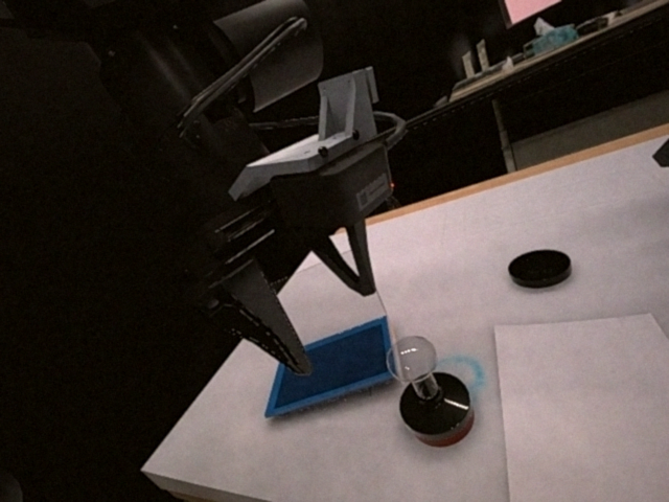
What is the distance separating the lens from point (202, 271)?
0.590 feet

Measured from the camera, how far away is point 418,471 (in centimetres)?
21.4

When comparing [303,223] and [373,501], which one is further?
[373,501]

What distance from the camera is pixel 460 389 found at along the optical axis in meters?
0.23

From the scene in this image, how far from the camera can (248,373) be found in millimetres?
393

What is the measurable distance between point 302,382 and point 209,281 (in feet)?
0.65

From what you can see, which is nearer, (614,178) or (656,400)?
(656,400)

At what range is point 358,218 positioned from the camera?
0.13 metres

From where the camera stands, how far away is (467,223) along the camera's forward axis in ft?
1.58

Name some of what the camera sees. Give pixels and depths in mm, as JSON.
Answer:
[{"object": "black cap", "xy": [535, 263], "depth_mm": 334}, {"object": "clear handled stamp", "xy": [434, 417], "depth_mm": 221}]

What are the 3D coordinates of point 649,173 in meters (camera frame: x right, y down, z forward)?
(0.372, -0.092, 0.381)

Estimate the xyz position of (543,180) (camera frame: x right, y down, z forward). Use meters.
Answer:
(0.314, -0.106, 0.488)

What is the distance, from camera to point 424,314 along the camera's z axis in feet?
1.14

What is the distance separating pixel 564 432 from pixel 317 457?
0.569 ft

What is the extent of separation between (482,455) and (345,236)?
0.49m

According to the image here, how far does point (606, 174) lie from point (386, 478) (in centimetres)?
45.6

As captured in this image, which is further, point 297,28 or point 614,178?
point 614,178

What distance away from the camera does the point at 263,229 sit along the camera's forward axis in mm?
204
